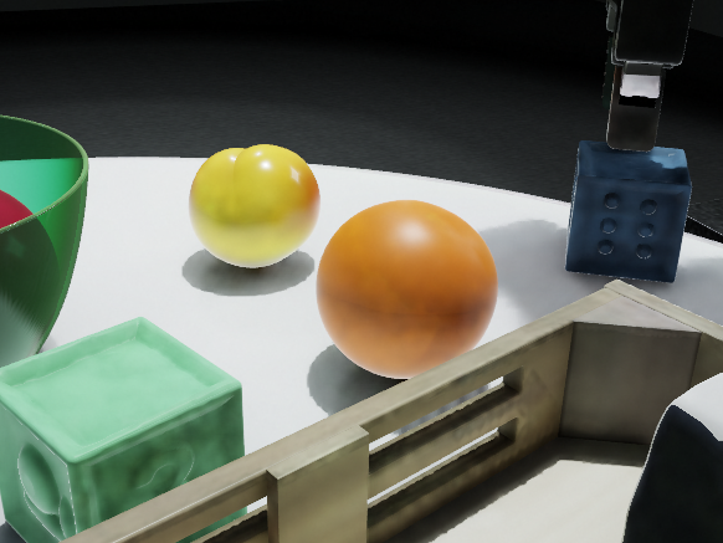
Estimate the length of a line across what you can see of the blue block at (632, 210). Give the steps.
True span ≈ 5.6 cm
Edge pixels: (571, 204), (686, 217)
Apparent span = √((686 - 571)² + (217 - 204)²) = 116 px
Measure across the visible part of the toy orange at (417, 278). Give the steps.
True span ≈ 6.9 cm
Edge pixels: (323, 323), (488, 246)
Apparent span = √((488 - 323)² + (323 - 246)²) = 182 px
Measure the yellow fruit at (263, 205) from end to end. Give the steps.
True span ≈ 6.1 cm
Edge pixels: (188, 205), (320, 205)
Apparent span = 320 - 188 = 132 px
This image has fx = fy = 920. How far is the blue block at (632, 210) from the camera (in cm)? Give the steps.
Depth = focal length × true span / apparent span = 920 × 5.6 / 116 = 44.4 cm
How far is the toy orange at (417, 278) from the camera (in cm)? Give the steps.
Depth = focal length × true span / apparent span = 920 × 6.9 / 182 = 34.9 cm
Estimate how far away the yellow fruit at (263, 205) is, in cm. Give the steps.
Depth = focal length × true span / apparent span = 920 × 6.1 / 132 = 42.5 cm
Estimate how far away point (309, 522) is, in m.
0.247
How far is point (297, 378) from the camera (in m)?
0.368
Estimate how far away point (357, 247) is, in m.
0.338
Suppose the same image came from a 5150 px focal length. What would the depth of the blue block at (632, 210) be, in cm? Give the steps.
Depth = focal length × true span / apparent span = 5150 × 5.6 / 116 = 248.6 cm
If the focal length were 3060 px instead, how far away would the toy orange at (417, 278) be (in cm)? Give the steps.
Depth = focal length × true span / apparent span = 3060 × 6.9 / 182 = 116.0 cm
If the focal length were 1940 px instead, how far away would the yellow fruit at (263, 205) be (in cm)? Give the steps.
Depth = focal length × true span / apparent span = 1940 × 6.1 / 132 = 89.7 cm
